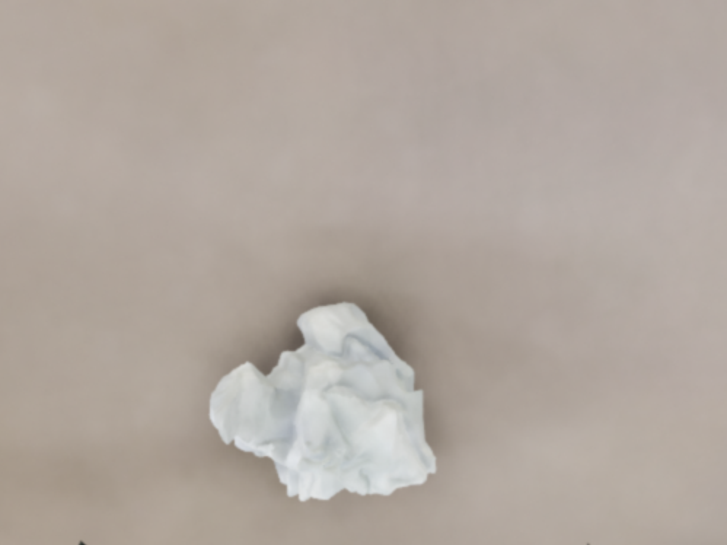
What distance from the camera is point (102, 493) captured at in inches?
9.69

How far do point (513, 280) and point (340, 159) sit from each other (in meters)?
0.06

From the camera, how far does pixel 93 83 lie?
0.675 ft

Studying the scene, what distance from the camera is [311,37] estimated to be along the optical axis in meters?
0.20

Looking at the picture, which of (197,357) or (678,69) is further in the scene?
(197,357)

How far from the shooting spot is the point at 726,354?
0.24 m

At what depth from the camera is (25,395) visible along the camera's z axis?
0.768 ft

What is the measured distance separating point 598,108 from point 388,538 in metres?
0.15

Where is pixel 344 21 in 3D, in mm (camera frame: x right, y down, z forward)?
(-6, -65, 204)

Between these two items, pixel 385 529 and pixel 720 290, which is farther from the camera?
pixel 385 529

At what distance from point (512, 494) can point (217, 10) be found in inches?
6.75

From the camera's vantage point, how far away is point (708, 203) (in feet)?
0.73

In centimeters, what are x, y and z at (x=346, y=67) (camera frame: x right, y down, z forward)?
(-0.5, -5.4, 20.7)

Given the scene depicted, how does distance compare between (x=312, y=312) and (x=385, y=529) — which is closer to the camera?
(x=312, y=312)

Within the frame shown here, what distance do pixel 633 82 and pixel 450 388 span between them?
0.326ft

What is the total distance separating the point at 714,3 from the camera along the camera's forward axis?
206mm

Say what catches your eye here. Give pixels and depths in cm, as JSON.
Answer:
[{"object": "crumpled white paper ball", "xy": [312, 424], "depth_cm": 19.4}]

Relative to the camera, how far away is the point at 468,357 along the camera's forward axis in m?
0.23
